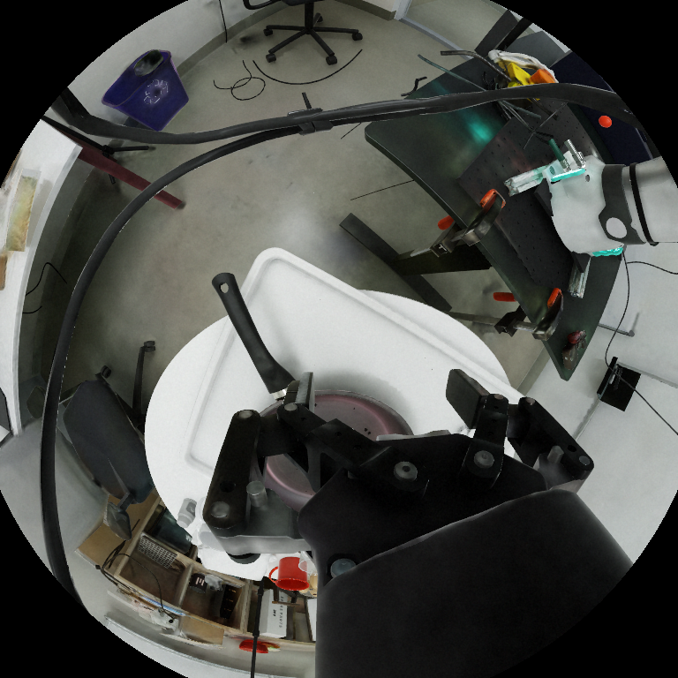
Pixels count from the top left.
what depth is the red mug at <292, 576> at around 443 millimetres
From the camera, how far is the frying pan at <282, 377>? around 342 millimetres
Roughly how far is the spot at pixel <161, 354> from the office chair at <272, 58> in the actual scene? around 1724 millimetres
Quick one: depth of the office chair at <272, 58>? around 748 millimetres
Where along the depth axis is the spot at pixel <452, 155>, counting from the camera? around 280 millimetres
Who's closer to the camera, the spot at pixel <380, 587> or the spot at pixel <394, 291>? the spot at pixel <380, 587>
